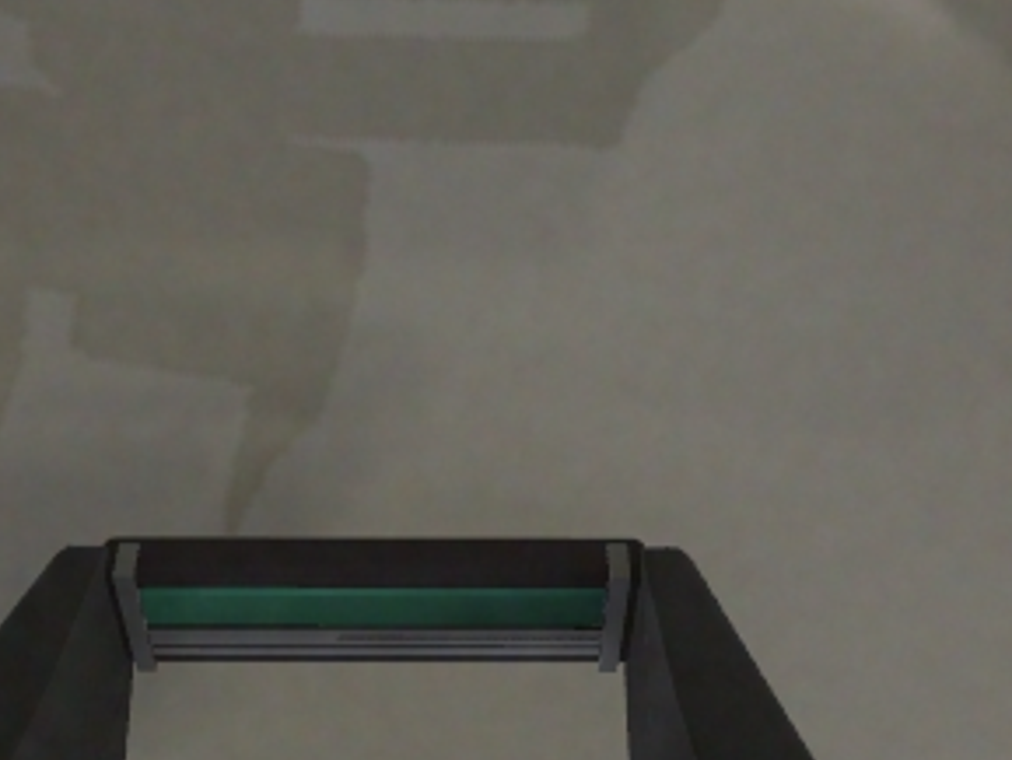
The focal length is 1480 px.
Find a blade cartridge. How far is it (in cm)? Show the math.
Pixel: (148, 604)
Edges: (112, 604), (637, 604)
Size in pixels = 637 - 112 = 525 px
Real size ≈ 3.7 cm
Distance from the camera = focal length × real size / size in pixels = 1480 × 3.7 / 525 = 10.4 cm
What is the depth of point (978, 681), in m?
0.17
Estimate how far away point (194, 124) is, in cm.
11.9
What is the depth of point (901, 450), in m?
0.14
